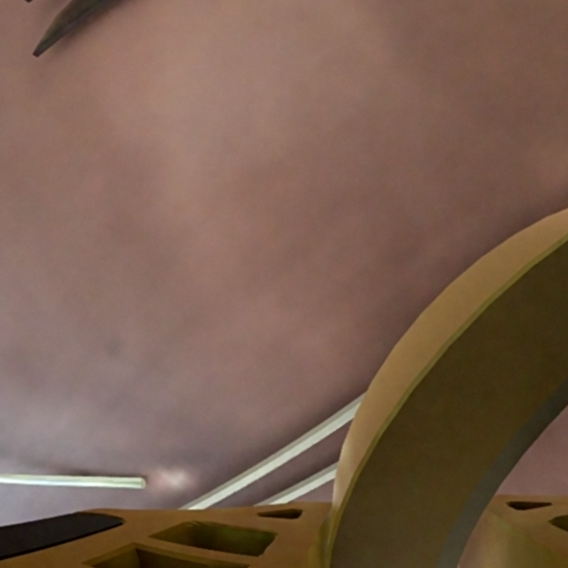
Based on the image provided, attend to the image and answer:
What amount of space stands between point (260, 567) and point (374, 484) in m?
0.018

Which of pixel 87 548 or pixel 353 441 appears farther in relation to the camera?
pixel 353 441

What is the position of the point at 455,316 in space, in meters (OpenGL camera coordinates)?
(0.019, -0.004, -0.046)

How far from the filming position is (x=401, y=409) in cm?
4.4

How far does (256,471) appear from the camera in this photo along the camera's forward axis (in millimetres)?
97

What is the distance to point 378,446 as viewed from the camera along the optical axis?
4.5 cm

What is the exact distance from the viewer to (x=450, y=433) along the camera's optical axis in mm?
43

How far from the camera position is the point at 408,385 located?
44 mm

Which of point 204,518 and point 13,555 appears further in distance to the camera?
point 204,518

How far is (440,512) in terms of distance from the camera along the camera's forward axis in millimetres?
45

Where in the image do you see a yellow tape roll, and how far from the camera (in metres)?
[411, 415], 0.044 metres

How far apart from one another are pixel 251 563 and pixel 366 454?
0.018 meters

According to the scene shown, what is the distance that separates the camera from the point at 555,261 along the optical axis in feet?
0.130

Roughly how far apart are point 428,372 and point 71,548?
38 millimetres

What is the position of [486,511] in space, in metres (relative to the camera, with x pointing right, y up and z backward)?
(0.025, -0.031, -0.049)

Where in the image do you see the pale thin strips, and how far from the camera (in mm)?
[277,462], 96 mm

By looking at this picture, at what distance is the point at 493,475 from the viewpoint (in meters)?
0.043
